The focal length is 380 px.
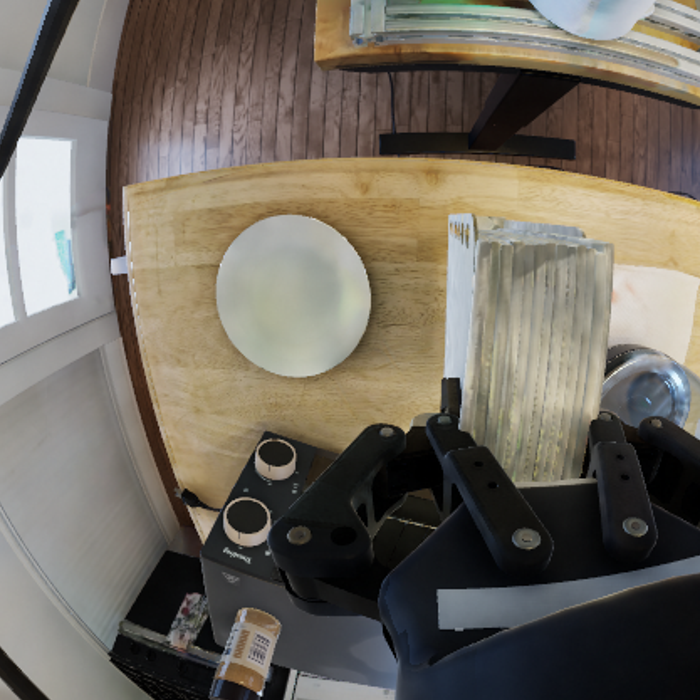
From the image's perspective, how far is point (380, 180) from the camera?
35.3cm

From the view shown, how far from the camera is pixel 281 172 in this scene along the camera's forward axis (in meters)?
0.367

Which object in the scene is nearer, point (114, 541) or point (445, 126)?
point (445, 126)

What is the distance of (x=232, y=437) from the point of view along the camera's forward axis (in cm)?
49.0

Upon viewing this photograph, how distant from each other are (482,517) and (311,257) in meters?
0.347

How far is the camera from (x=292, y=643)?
324 millimetres

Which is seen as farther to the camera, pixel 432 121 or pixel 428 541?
pixel 432 121

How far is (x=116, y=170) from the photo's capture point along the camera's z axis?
4.213 ft

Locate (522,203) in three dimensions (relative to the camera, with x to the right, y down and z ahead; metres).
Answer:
(0.167, -0.147, 0.333)

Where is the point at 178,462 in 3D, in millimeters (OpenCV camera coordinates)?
(-265, 165, 529)

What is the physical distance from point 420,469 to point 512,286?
6.3cm

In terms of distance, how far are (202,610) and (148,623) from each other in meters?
0.285

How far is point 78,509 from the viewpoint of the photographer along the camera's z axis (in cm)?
121.4

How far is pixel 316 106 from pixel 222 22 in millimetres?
578

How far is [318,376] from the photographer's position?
43.7cm

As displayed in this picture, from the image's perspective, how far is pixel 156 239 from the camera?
1.368 ft

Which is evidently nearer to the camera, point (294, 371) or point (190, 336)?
point (294, 371)
